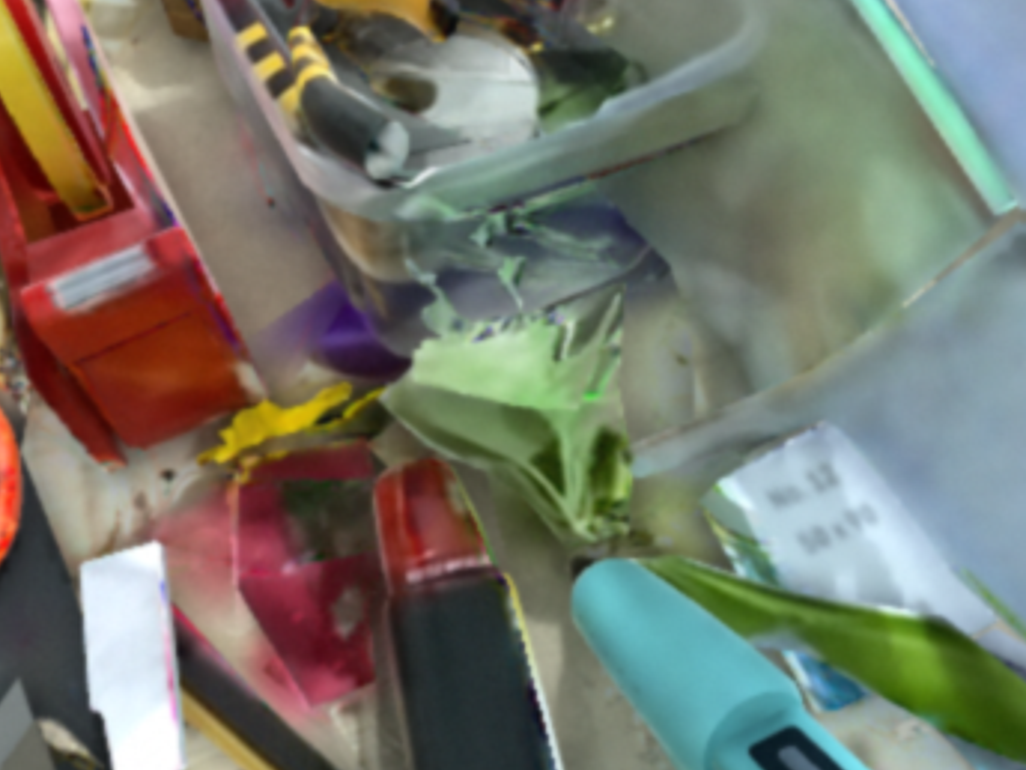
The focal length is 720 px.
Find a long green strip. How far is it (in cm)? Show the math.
Position in the image: (973, 711)
Edge pixels: (902, 707), (942, 617)
Span in pixels = √((942 − 902)² + (707 − 617)²) = 98 px
Real span ≈ 2.8 cm
Depth = focal length × real span / span in pixels = 720 × 2.8 / 98 = 20.6 cm
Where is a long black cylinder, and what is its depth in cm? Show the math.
Position in the image: (481, 667)
Edge pixels: (397, 702), (536, 667)
Span in pixels = √((536 − 397)² + (702 − 667)²) = 143 px
Real span ≈ 3.9 cm
Depth = focal length × real span / span in pixels = 720 × 3.9 / 143 = 19.6 cm
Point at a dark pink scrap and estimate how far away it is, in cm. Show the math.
Position in the image: (299, 580)
Edge pixels: (300, 448), (320, 706)
Span in pixels = √((320 − 300)² + (706 − 448)²) = 259 px
Real span ≈ 9.1 cm
Depth = focal length × real span / span in pixels = 720 × 9.1 / 259 = 25.3 cm
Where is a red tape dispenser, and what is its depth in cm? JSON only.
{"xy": [79, 213], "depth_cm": 26.2}
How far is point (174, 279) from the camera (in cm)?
21.6
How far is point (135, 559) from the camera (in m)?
0.241
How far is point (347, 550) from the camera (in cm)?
25.2
